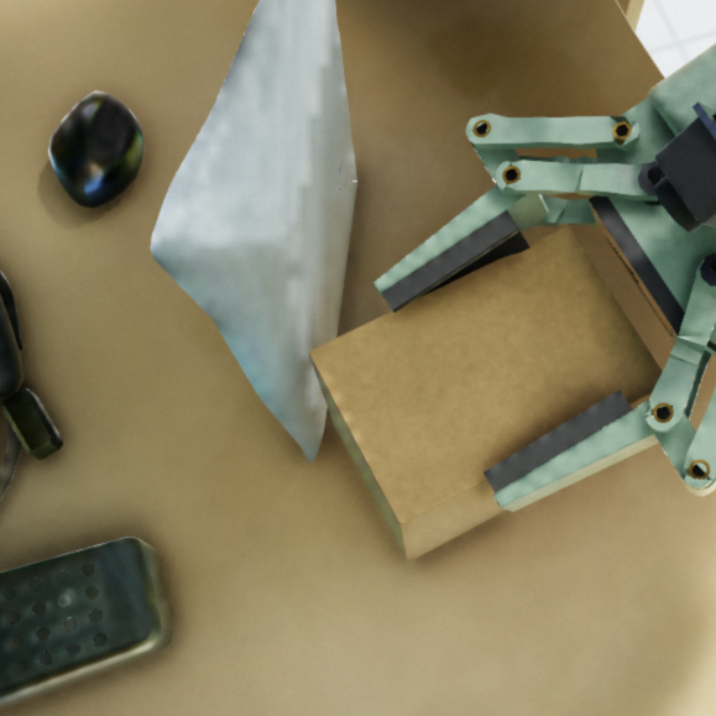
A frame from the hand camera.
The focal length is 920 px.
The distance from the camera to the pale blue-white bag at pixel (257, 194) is 24.9 centimeters.
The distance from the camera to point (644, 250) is 27.8 centimeters.
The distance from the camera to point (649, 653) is 33.7 centimeters.
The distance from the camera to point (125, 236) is 42.1 centimeters.
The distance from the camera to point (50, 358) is 40.2 centimeters.
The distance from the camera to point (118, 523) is 37.3 centimeters.
